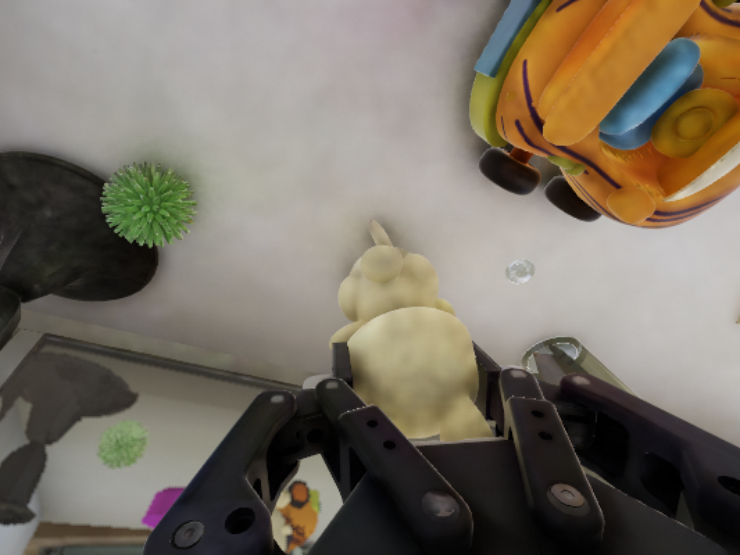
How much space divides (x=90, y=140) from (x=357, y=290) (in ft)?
0.487

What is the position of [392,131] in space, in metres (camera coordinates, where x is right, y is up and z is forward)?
(0.010, 0.071, 0.168)

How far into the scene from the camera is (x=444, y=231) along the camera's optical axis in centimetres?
20.8

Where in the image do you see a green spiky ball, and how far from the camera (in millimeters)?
[152, 199], 144 millimeters

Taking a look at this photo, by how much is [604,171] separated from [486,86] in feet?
0.184

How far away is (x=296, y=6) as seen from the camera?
13.3 centimetres

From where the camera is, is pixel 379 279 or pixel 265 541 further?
pixel 379 279

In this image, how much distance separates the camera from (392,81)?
0.154 m

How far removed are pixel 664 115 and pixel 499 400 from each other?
118 millimetres

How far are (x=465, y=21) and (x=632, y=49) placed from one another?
0.070m

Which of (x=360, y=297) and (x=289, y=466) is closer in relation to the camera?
(x=289, y=466)

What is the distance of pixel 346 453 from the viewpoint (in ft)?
0.308

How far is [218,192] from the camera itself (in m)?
0.175

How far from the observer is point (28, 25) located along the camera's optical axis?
0.406ft

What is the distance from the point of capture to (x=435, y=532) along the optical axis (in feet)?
0.204

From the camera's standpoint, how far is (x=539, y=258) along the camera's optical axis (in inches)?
9.07

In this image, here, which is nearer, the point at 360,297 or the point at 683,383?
the point at 360,297

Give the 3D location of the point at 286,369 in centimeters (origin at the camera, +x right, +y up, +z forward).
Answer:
(-6.9, -7.5, 27.2)
